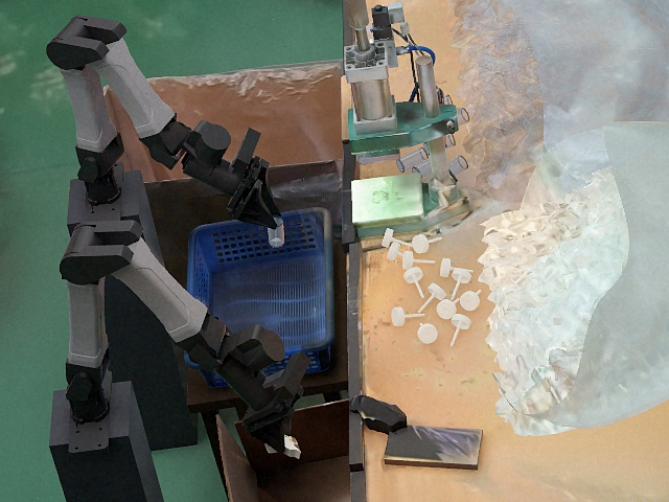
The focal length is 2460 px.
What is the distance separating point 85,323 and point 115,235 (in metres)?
0.183

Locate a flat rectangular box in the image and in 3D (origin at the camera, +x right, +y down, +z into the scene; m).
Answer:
(435, 454), at (0.167, 0.336, 4.063)

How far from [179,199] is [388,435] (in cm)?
97.6

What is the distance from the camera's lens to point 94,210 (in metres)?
4.725

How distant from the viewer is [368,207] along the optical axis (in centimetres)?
454.1

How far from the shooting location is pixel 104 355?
4190mm

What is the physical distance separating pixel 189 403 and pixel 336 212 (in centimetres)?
55.8

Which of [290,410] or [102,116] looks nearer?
[290,410]

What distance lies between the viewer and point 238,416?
507.6cm

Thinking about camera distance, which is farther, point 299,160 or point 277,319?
point 299,160

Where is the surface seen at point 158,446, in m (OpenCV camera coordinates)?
(-0.365, 0.404, 5.095)

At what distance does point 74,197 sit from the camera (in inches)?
187.99

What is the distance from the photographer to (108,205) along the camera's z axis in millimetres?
4731

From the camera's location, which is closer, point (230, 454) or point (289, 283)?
point (230, 454)

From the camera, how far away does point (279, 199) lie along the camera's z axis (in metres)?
4.890

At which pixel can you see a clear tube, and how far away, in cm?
(276,237), 462.7 cm

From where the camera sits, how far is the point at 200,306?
4092mm

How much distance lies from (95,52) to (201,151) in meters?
0.263

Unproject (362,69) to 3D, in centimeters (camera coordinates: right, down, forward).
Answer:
(4.9, -31.9, 432.5)
